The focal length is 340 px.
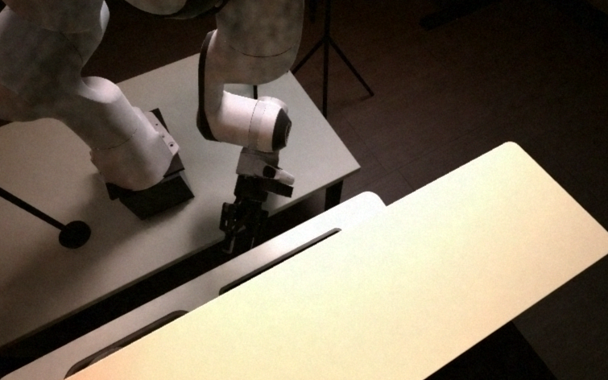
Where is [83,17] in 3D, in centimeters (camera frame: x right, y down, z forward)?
(-26.4, -20.6, 41.1)

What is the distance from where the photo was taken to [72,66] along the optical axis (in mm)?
504

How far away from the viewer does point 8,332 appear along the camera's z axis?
2.449 feet

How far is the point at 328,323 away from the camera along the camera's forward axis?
260 mm

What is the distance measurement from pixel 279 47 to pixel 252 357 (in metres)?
0.341

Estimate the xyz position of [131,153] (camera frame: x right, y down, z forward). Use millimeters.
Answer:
(-346, -73, 690)

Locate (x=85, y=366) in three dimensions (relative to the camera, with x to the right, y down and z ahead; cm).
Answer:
(-38.8, 31.5, 61.0)

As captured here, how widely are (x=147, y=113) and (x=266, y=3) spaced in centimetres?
61.3

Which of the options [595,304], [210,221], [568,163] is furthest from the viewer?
[568,163]

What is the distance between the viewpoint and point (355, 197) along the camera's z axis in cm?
75.3

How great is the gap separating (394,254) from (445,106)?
148.3 cm

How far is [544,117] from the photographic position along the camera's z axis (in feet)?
5.041

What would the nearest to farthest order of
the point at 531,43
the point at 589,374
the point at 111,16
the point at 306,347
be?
the point at 306,347, the point at 589,374, the point at 531,43, the point at 111,16

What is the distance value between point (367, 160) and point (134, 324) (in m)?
1.067

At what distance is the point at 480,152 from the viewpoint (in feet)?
4.782

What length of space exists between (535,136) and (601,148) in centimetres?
26.3

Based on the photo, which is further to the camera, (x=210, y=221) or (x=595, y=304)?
(x=595, y=304)

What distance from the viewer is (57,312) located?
2.507 feet

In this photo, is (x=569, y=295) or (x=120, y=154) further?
(x=569, y=295)

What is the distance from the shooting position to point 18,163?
951 mm

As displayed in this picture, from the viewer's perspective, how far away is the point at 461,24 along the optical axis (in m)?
1.838

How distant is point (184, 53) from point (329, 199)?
122.0 centimetres

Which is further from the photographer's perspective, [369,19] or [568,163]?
[369,19]
